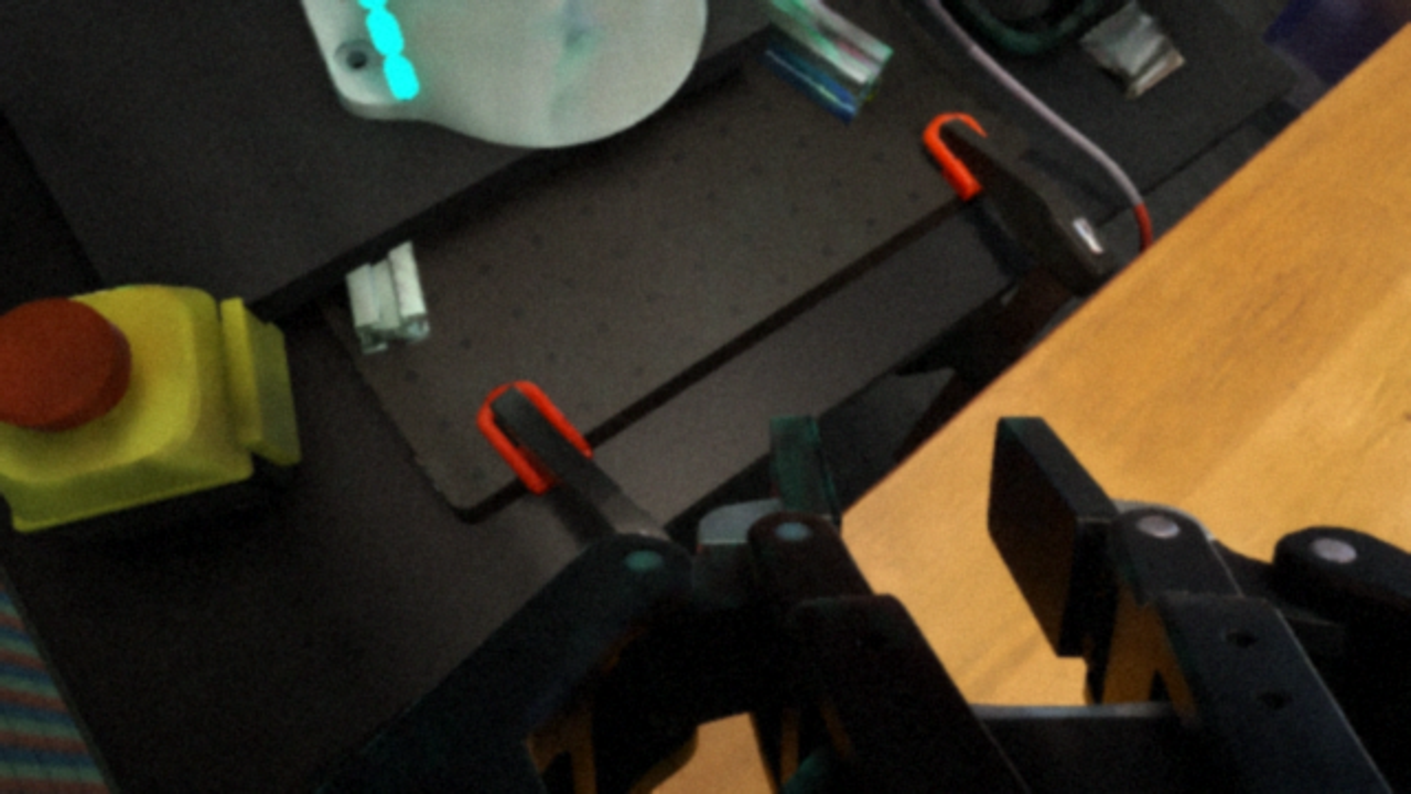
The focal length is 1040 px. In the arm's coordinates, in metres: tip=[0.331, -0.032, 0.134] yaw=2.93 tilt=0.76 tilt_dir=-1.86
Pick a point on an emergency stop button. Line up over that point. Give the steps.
Emergency stop button: at (76, 442)
Spot straight below the gripper: (786, 619)
Error right in the image ≈ -0.229 m
Error up in the image ≈ 0.064 m
Image right, in the arm's axes = (cos(yaw), sin(yaw)) = (cos(2.93), sin(2.93)) = (-0.978, 0.210)
Image up, in the arm's axes = (-sin(yaw), cos(yaw)) = (-0.210, -0.978)
Move = error right × image right + error up × image up = -0.229 × (-0.978, 0.210) + 0.064 × (-0.210, -0.978) = (0.211, -0.111) m
Target = tip + move = (0.331, -0.032) + (0.211, -0.111) = (0.542, -0.143) m
Distance to move = √(0.211² + (-0.111)²) = 0.238 m
Lined up to begin with (within 0.02 m)? 0.238 ≥ 0.02, so no
